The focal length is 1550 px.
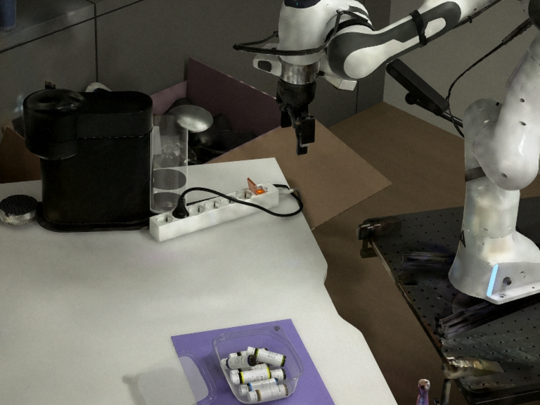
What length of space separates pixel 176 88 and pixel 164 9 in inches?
10.62

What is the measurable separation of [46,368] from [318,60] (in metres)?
0.819

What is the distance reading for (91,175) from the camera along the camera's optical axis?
347.0 cm

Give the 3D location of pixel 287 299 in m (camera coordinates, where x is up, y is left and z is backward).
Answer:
(-0.209, -0.037, -3.334)

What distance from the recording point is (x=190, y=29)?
478.3 cm

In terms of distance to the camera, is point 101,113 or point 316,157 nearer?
point 101,113

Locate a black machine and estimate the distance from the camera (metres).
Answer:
(110, 129), 3.413 metres

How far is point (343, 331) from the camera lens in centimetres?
324.6

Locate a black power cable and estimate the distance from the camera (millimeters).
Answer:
(249, 203), 3496 millimeters

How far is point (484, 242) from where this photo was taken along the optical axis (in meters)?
3.195

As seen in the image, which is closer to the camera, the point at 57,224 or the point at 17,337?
the point at 17,337

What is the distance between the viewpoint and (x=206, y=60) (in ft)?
16.053

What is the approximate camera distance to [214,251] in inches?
137.11

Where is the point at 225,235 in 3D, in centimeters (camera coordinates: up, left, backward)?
(-7.6, 10.2, -353.8)

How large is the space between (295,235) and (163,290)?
37.0 cm

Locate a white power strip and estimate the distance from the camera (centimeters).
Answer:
(227, 210), 357.3 centimeters

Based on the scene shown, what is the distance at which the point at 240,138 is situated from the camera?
4.672m

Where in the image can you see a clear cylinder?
(171, 178)

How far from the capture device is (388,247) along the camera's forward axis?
3.461 metres

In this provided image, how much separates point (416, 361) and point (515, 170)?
146.2cm

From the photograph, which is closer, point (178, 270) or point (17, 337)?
point (17, 337)

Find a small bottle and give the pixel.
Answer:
(278, 359)
